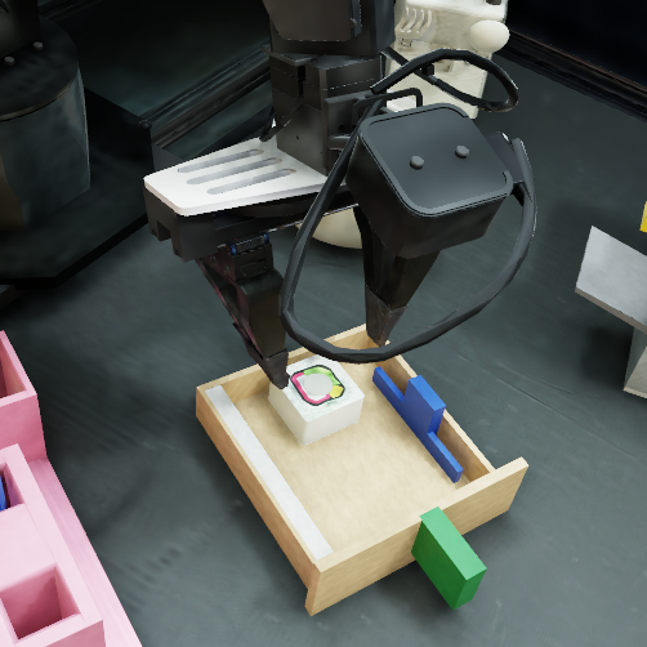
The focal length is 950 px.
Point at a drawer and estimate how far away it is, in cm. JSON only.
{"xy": [437, 474], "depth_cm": 50.7}
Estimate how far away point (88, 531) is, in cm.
45.2
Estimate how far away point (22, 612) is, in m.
0.345
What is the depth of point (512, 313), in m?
0.608
